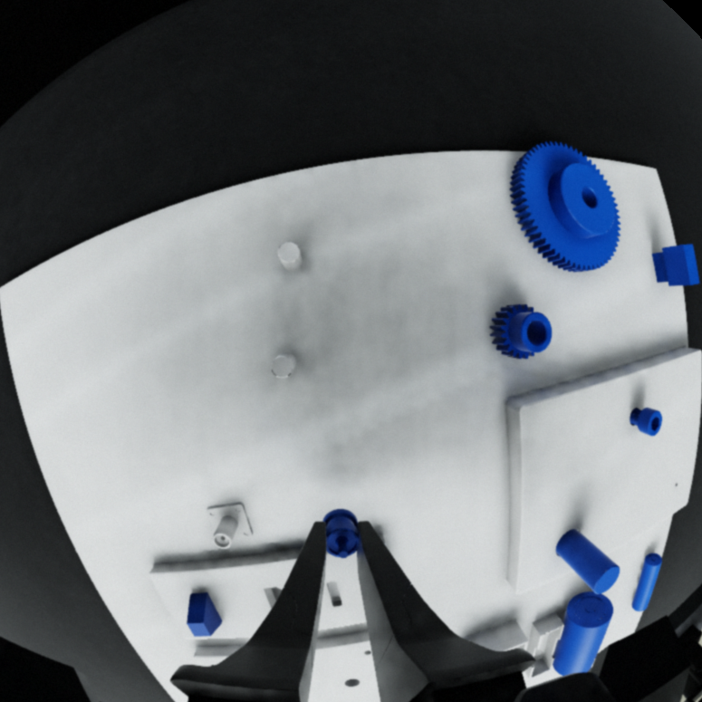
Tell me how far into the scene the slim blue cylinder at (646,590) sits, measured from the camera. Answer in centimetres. 16.3 centimetres
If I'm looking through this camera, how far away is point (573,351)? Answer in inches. 6.0 inches
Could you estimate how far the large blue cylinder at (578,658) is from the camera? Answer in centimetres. 14.0 centimetres
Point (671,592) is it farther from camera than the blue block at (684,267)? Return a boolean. true
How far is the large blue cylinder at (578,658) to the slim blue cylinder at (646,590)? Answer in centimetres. 7.8 centimetres
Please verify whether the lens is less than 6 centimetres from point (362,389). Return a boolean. false
